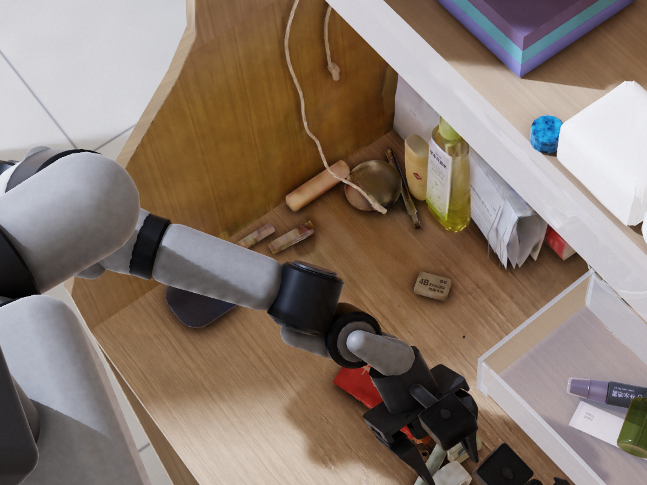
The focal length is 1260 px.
<question>Assess if the yellow green bottle seen at (x=447, y=167) is at a larger distance from the camera than the white rounded cube seen at (x=643, y=167).</question>
<answer>yes</answer>
<question>how far away is the small brownish bar seen at (x=307, y=229) from the camera in this shot
Roughly is fine. Tell me briefly.</question>
<answer>It's roughly 1.5 metres from the lens.</answer>
<question>Estimate depth: the cosmetic tube seen at (x=592, y=424). Roughly is fine. Tell me briefly.</question>
<answer>About 1.4 metres.</answer>
<question>Which of these is closer to the viewer: the point at (x=600, y=93) or the point at (x=524, y=210)? Tell me briefly.</question>
<answer>Looks like the point at (x=600, y=93).</answer>
<question>What's the range from the camera to the point at (x=291, y=297)? Roughly is fine. Tell me briefly.</question>
<answer>The depth is 1.2 metres.</answer>
